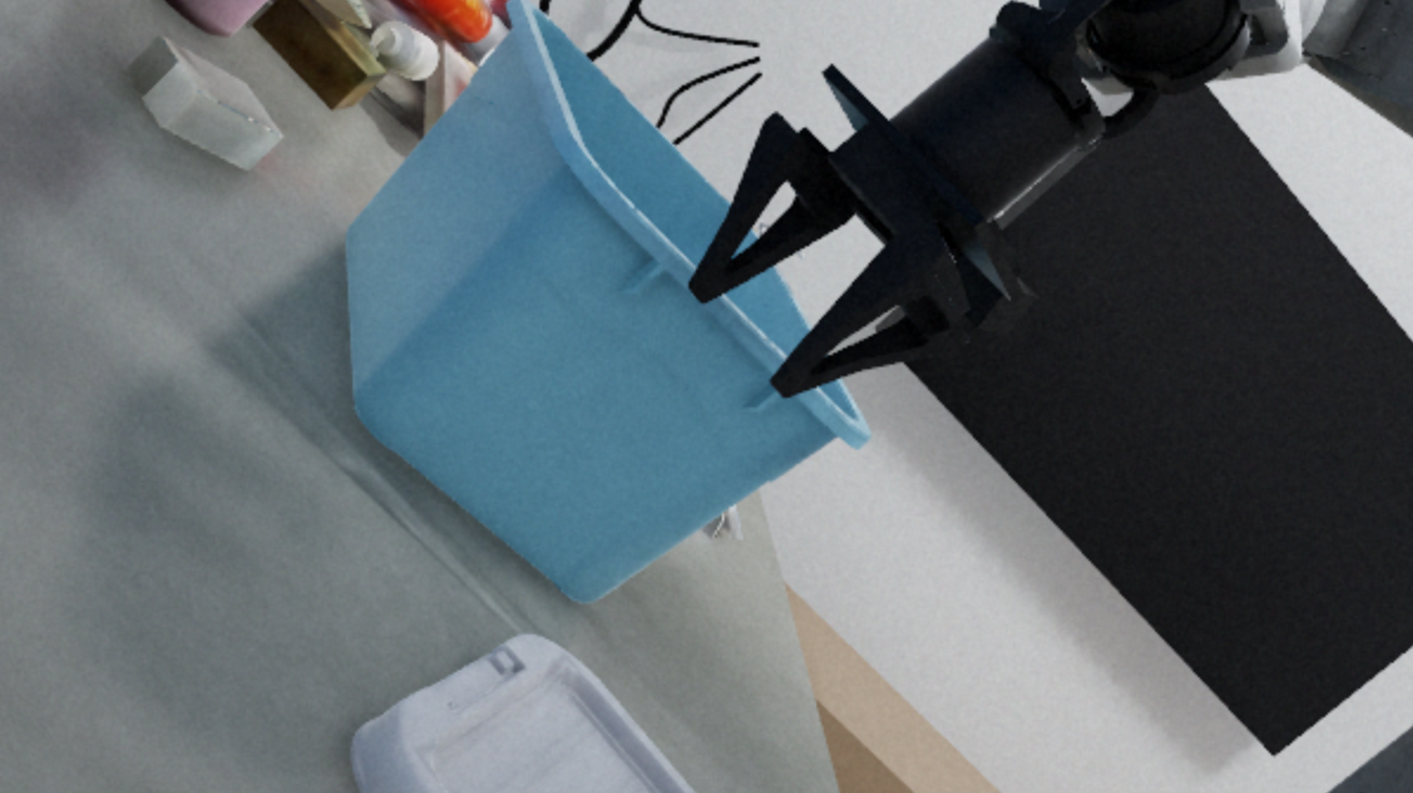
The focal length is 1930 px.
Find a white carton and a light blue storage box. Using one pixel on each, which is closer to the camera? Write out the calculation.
White carton: pixel (176, 102), depth ≈ 96.6 cm
Light blue storage box: pixel (512, 237), depth ≈ 86.7 cm
Depths: 86.7 < 96.6
Closer to the camera: light blue storage box
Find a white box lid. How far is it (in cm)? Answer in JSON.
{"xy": [524, 775], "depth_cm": 73.1}
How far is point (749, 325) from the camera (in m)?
0.876
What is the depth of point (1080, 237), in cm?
263.8
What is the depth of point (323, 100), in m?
1.279
